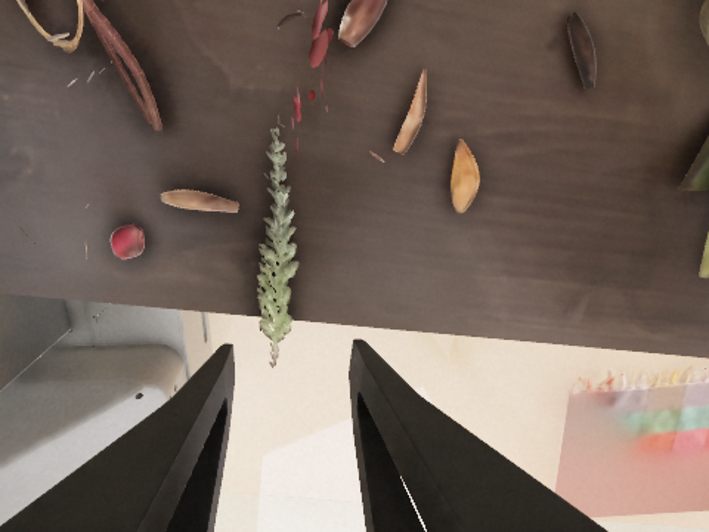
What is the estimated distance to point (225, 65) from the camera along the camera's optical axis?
0.439 ft

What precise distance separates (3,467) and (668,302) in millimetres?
680

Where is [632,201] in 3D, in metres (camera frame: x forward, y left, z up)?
(0.175, -0.112, 0.026)

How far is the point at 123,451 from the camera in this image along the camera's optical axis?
0.191 ft

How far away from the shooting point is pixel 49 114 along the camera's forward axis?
0.422ft

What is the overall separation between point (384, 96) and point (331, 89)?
20 mm

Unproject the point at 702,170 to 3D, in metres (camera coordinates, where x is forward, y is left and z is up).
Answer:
(0.165, -0.129, 0.036)

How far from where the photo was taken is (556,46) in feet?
0.494

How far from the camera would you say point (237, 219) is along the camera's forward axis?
15.1cm

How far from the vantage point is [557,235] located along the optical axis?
175mm

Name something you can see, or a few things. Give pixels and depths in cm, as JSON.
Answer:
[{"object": "dry bract", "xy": [179, 198], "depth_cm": 14.0}, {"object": "green sprig", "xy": [285, 294], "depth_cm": 16.0}, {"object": "small dried orange leaf", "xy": [468, 182], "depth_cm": 15.7}]

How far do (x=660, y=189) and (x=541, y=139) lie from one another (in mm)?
57

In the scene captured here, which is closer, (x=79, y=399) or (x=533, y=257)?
(x=533, y=257)

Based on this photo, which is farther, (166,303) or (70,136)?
(166,303)

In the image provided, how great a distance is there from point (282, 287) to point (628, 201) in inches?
5.72

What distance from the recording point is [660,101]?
6.43 inches

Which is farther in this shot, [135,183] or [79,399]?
[79,399]

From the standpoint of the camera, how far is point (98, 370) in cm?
57.2
